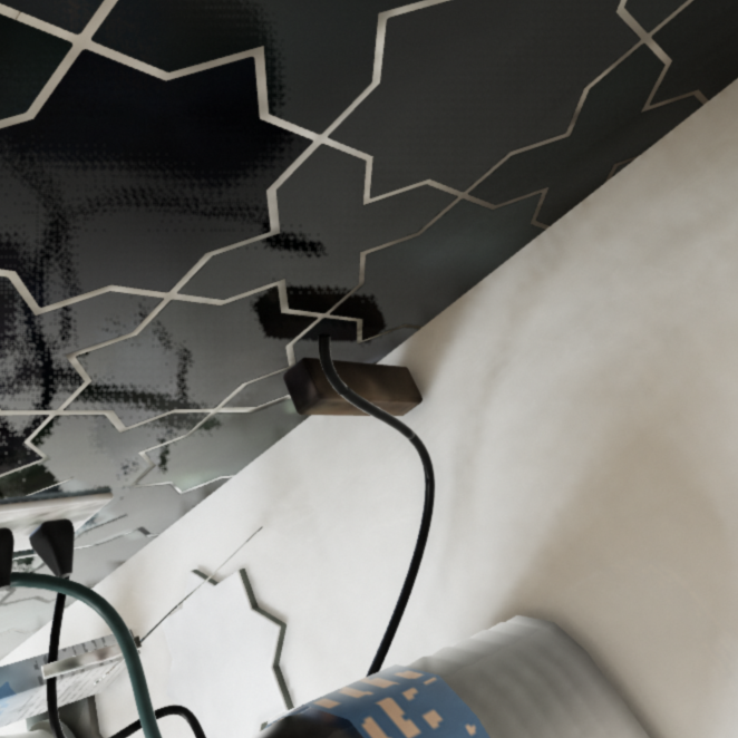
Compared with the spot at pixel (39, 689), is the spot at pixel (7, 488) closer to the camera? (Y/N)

Y

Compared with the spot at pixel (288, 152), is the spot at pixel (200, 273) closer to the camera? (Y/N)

N

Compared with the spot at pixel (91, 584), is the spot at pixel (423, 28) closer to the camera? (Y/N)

Y

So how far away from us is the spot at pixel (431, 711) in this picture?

340 mm

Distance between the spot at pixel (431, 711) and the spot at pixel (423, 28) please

275 mm

